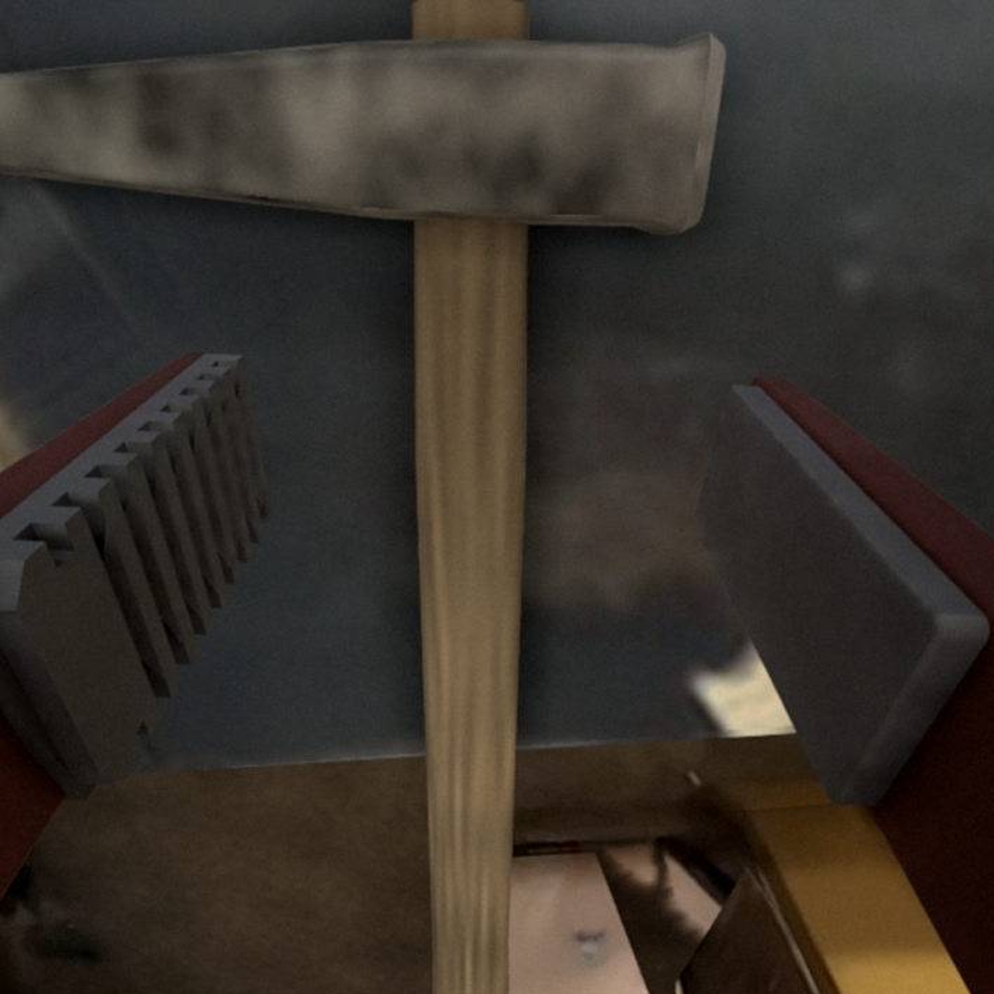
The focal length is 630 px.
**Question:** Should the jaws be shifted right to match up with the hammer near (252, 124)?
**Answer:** Nope.

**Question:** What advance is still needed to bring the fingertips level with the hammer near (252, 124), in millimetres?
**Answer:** 59

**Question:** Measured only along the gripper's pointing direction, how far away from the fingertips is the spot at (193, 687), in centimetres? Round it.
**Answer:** 6

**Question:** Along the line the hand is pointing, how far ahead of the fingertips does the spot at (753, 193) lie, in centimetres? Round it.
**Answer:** 9

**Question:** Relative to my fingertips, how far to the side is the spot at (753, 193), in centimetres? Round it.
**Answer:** right 6

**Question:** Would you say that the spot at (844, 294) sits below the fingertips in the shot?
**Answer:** Nope.

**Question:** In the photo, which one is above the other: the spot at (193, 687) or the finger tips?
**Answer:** The finger tips.

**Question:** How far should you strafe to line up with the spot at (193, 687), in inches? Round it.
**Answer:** left 3

